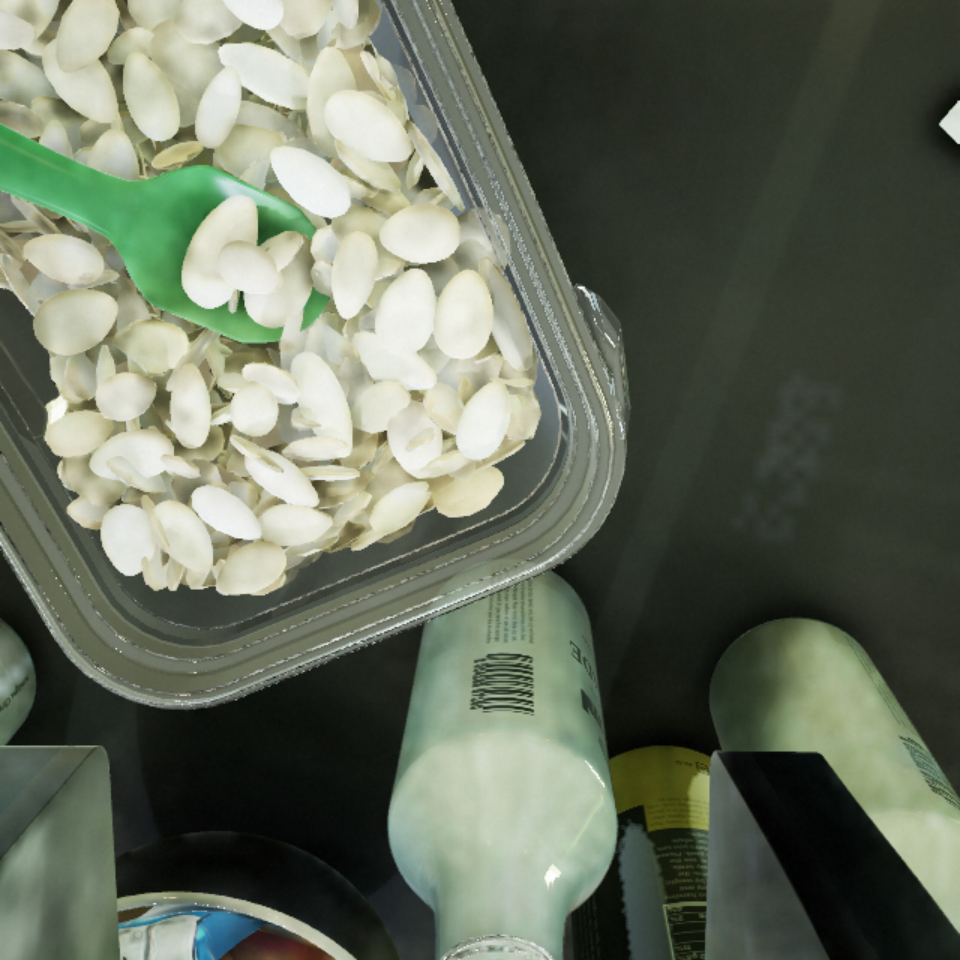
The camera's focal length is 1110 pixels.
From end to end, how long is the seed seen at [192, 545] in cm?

2

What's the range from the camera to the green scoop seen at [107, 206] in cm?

23

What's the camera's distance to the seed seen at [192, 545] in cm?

26

